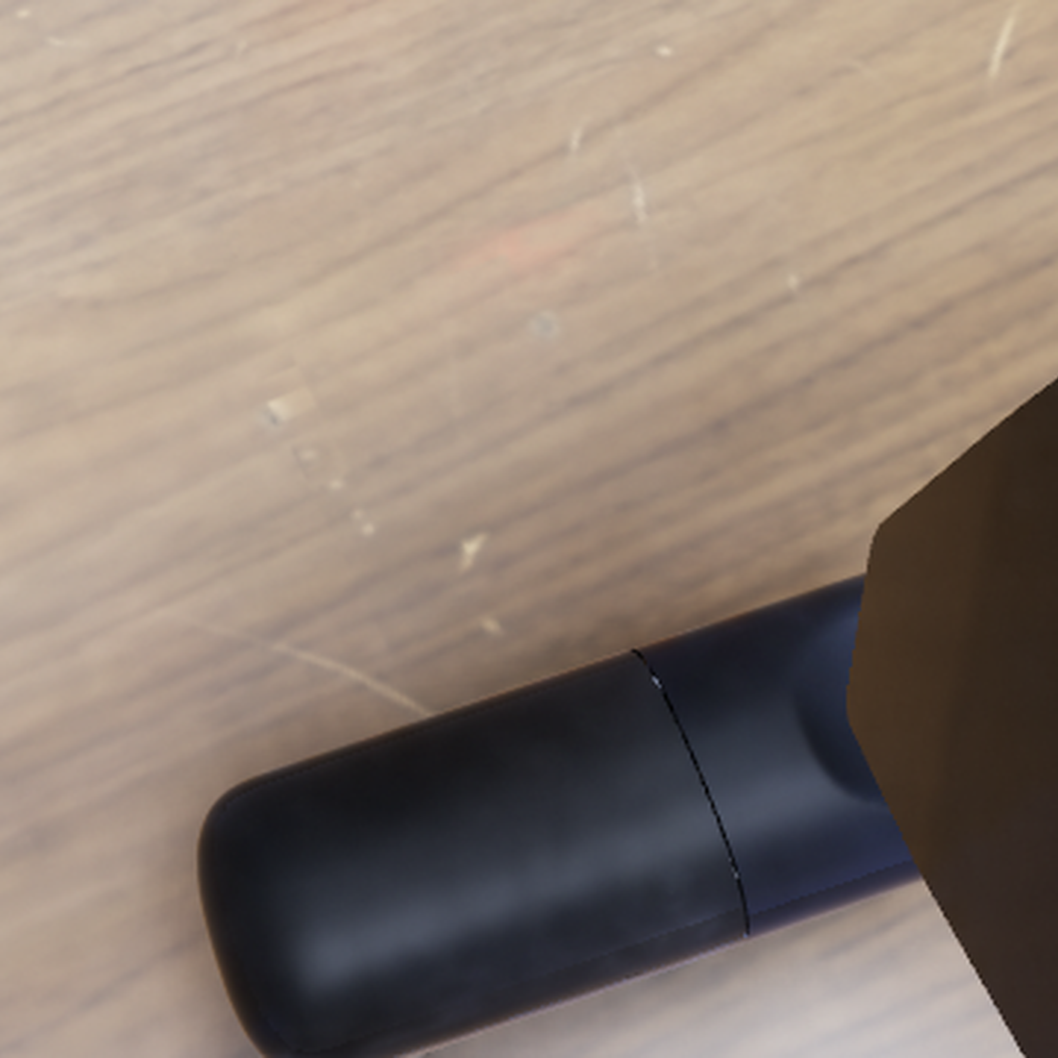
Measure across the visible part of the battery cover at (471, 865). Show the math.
Physical size ≈ 6.7 cm
Endpoints: (211, 954), (703, 787)
Size in the image = √((703 - 211)² + (954 - 787)²) = 520 px
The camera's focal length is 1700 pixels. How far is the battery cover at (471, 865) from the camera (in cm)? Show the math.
Distance from the camera = focal length × physical size / size in the image = 1700 × 6.7 / 520 = 21.9 cm
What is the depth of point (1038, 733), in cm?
6.8
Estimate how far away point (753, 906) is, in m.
0.218
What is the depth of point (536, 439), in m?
0.262
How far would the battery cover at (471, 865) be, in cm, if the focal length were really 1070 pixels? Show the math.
Distance from the camera = focal length × physical size / size in the image = 1070 × 6.7 / 520 = 13.8 cm
